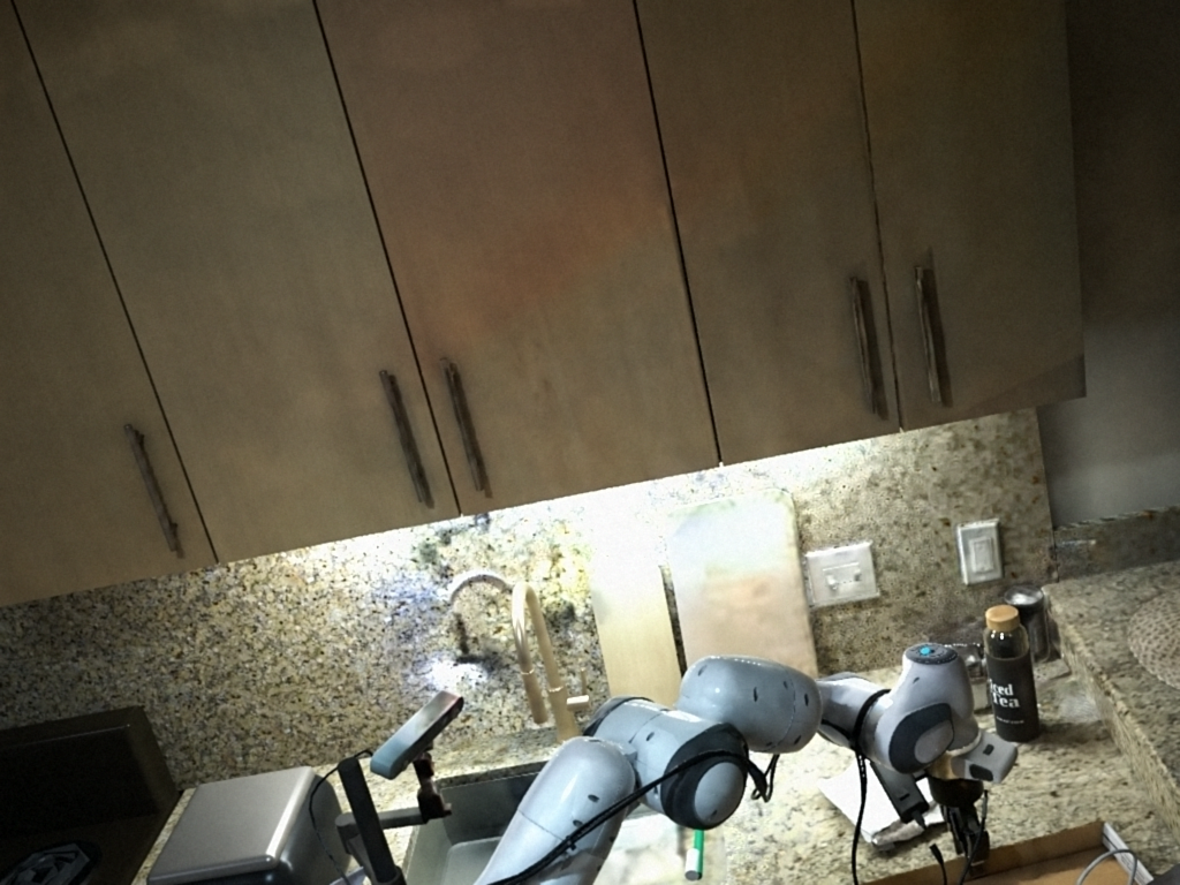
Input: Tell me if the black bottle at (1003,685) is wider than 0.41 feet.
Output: no
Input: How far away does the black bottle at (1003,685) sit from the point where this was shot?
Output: around 6 feet
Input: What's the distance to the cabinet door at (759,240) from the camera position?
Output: around 6 feet
